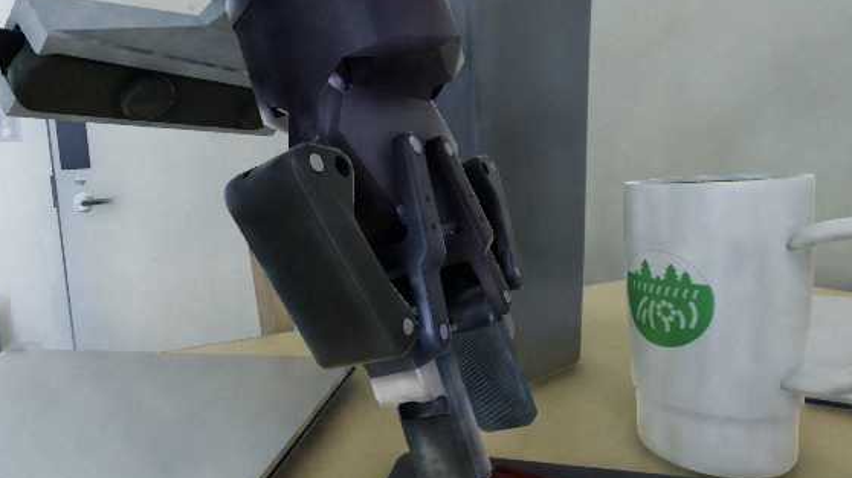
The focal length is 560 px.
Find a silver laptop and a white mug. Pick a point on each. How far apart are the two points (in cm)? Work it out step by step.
Silver laptop: at (118, 474), depth ~ 28.4 cm
White mug: at (745, 371), depth ~ 26.3 cm
Gap in the image plane ~ 31.1 cm
Depth gap = 28.4 - 26.3 = 2.1 cm
Total distance = sqrt(gap in the image plane**2 + depth gap**2) = sqrt(31.1**2 + 2.1**2) = 31.2 cm
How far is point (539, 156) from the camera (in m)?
0.394
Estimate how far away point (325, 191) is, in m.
0.135
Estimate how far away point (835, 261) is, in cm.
61.6
